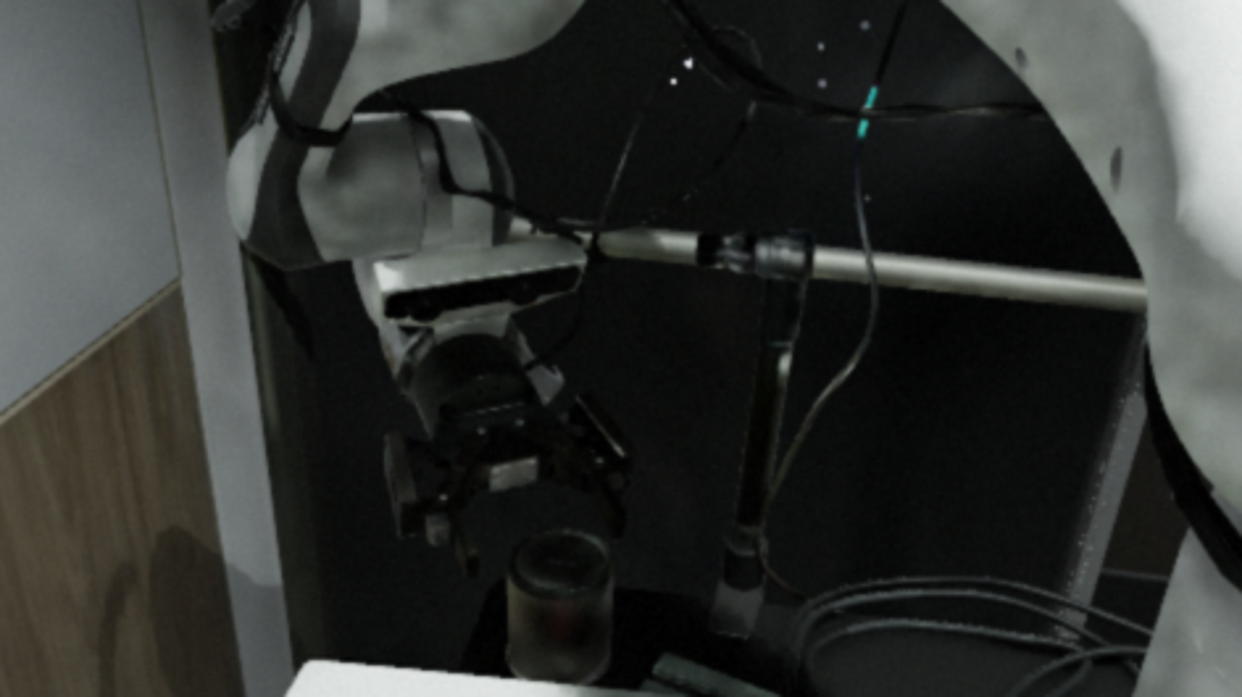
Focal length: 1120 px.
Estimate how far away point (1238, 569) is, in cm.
22.8
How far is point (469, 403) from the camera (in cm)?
71.3
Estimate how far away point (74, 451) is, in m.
1.022
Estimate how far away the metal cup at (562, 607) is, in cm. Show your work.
Physical size ≈ 5.8 cm
Edge pixels: (508, 607), (613, 607)
Apparent size = 613 − 508 = 105 px
Depth = focal length × physical size / apparent size = 1120 × 5.8 / 105 = 61.9 cm
